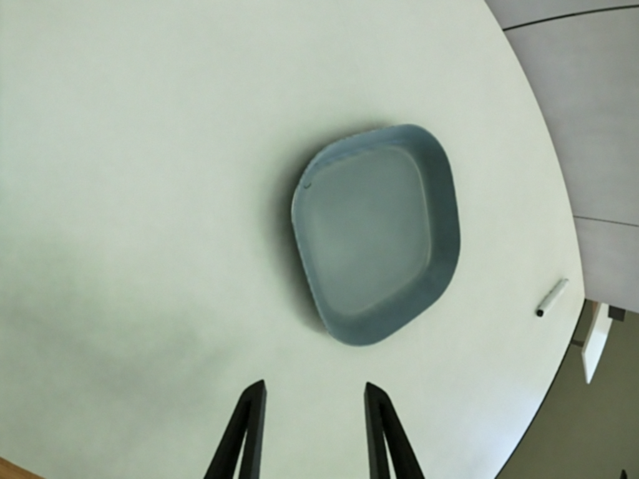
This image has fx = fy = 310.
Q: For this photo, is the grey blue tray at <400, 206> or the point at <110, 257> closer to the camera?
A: The point at <110, 257>
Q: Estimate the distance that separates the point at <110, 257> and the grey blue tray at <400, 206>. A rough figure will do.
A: About 19 cm
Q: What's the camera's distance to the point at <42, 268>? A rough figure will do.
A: About 11 cm
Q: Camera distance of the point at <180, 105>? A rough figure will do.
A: About 14 cm
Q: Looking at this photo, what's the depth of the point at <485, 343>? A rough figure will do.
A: About 33 cm
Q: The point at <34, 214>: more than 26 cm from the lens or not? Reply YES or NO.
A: NO
